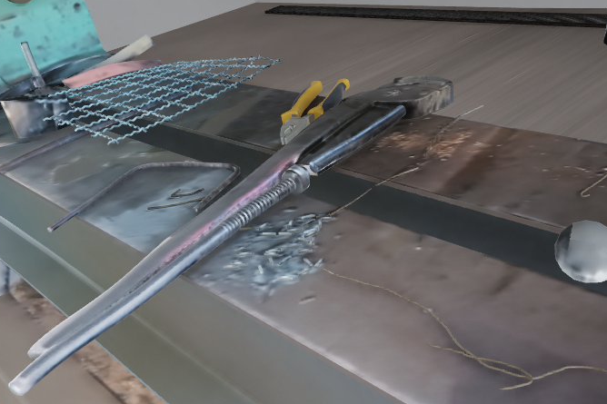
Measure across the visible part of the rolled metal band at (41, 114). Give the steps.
True span ≈ 8.5 cm
Endpoints: (8, 119), (68, 110)
Span in pixels = sqrt((68 - 8)^2 + (119 - 110)^2) = 61 px
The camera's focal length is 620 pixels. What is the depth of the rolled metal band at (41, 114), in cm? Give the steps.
Depth = focal length * true span / span in pixels = 620 * 8.5 / 61 = 86.4 cm
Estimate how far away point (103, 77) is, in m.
1.138
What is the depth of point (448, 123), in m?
0.704
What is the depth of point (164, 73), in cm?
108.1
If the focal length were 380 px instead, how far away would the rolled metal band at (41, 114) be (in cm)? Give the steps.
Depth = focal length * true span / span in pixels = 380 * 8.5 / 61 = 53.0 cm
